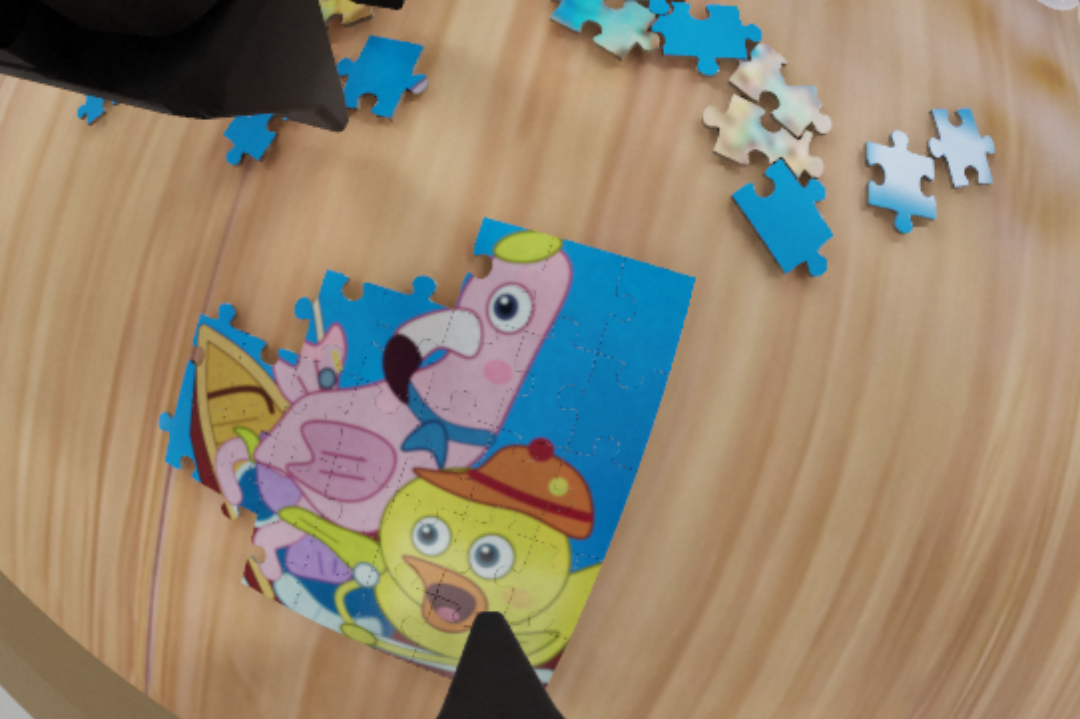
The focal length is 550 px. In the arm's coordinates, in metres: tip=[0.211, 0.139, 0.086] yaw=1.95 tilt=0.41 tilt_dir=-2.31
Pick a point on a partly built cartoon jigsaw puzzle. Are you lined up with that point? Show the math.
Partly built cartoon jigsaw puzzle: pixel (353, 500)
Going straight down, the gripper lands at: (498, 602)
Gap right in the picture: about -0.031 m
Gap up in the picture: about 0.021 m
Picture right, in the arm's axes = (cos(yaw), sin(yaw)) = (cos(1.95), sin(1.95)) = (-0.370, 0.929)
Picture up, in the arm's axes = (-sin(yaw), cos(yaw)) = (-0.929, -0.370)
Move = gap right * picture right + gap up * picture up = -0.031 * (-0.370, 0.929) + 0.021 * (-0.929, -0.370) = (-0.008, -0.037) m
Target = tip + move = (0.211, 0.139) + (-0.008, -0.037) = (0.203, 0.102) m
Distance to move = sqrt((-0.008)^2 + (-0.037)^2) = 0.038 m
Lined up (within 0.02 m)? 0.038 >= 0.02, so no
